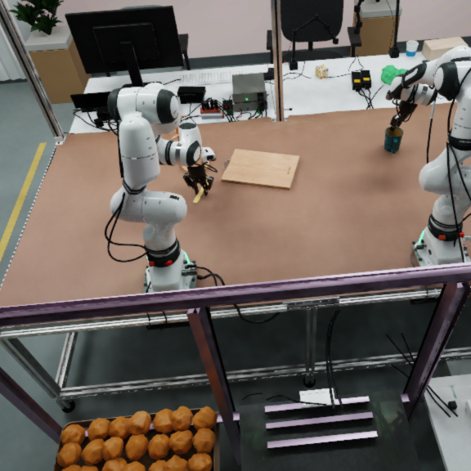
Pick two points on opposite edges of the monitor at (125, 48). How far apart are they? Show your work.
Actual span ≈ 56.0 cm
Endpoints: (78, 52), (180, 44)
Span in the image = √((180 - 78)² + (52 - 44)²) = 102 px
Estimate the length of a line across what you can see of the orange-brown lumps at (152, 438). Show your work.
Actual span ≈ 54.7 cm
Endpoints: (60, 438), (215, 438)
Span in the image = 215 - 60 = 155 px
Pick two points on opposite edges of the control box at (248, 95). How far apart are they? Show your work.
Actual span ≈ 18.4 cm
Endpoints: (232, 97), (266, 94)
Span in the image = √((266 - 232)² + (97 - 94)²) = 34 px
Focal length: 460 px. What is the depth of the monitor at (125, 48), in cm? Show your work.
Depth = focal length × actual span / span in the image = 460 × 56.0 / 102 = 252.5 cm
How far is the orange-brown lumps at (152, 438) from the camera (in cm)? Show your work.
Depth = focal length × actual span / span in the image = 460 × 54.7 / 155 = 162.3 cm
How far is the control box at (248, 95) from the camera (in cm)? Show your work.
Depth = focal length × actual span / span in the image = 460 × 18.4 / 34 = 248.9 cm
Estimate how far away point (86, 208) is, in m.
2.08
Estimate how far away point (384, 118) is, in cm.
246.6
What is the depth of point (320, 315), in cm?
251.7
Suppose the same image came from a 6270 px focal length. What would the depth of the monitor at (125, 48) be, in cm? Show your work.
Depth = focal length × actual span / span in the image = 6270 × 56.0 / 102 = 3442.4 cm
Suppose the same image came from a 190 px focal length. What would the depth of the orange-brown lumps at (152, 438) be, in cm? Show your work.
Depth = focal length × actual span / span in the image = 190 × 54.7 / 155 = 67.1 cm
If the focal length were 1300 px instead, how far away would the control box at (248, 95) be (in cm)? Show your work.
Depth = focal length × actual span / span in the image = 1300 × 18.4 / 34 = 703.5 cm
